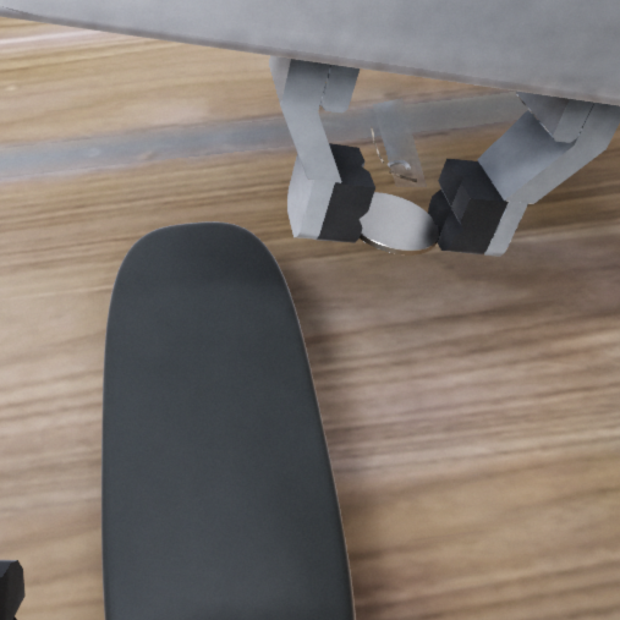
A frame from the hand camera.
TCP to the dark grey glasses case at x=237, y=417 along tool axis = 0.099 m
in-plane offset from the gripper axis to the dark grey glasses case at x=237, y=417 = left 0.019 m, then down 0.016 m
